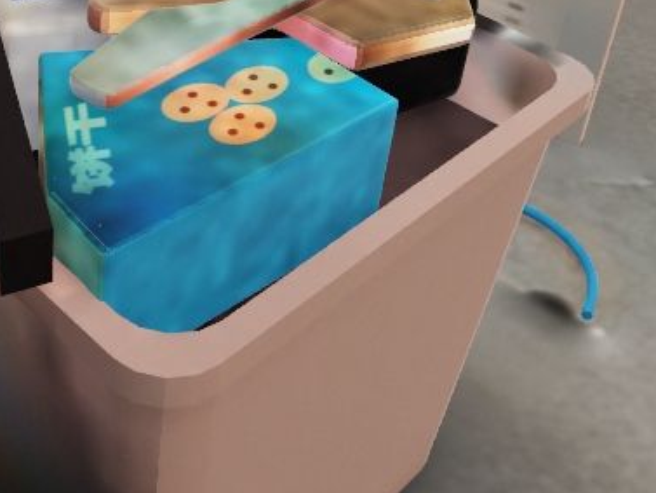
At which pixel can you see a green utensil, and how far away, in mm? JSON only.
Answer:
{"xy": [110, 68], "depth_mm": 530}

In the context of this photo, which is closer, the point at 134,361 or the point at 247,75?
the point at 134,361

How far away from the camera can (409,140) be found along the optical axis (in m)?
0.671

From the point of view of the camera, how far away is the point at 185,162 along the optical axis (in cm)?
50.4

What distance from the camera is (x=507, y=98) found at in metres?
0.693

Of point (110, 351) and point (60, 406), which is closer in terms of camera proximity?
point (110, 351)

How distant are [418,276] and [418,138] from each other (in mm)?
98

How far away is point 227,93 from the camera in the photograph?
0.550 meters

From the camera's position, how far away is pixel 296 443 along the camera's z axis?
59.1cm

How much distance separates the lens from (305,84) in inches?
22.25

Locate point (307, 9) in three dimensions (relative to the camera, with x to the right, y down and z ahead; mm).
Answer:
(-10, -111, 584)

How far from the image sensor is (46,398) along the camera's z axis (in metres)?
0.534

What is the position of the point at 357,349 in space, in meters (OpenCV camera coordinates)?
(0.014, 0.048, 0.592)

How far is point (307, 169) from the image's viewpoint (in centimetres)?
53.3

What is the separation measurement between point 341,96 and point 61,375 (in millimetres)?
172

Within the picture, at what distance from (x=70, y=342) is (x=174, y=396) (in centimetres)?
4.8

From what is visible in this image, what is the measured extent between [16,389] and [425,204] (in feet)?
0.645

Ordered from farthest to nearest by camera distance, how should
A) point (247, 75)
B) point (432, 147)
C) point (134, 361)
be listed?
point (432, 147), point (247, 75), point (134, 361)
